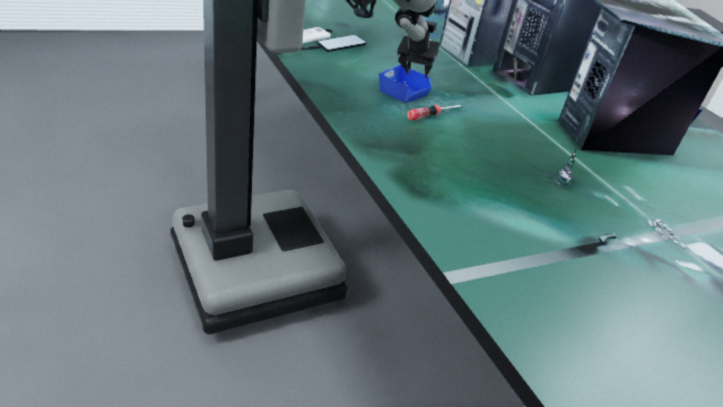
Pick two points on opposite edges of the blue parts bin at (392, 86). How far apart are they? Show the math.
True span ≈ 15.6 cm
Edge pixels: (379, 73), (428, 94)
Span in the image = √((428 − 379)² + (94 − 73)²) = 53 px
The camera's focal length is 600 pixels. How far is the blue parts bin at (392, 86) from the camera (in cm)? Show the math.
Distance from the camera = focal length × true span ÷ span in the image = 600 × 15.6 ÷ 53 = 176.6 cm
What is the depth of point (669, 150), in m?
1.688
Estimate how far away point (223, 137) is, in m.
1.652
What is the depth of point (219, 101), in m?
1.580
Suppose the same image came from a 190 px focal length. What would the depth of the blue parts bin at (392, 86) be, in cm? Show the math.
Distance from the camera = focal length × true span ÷ span in the image = 190 × 15.6 ÷ 53 = 55.9 cm
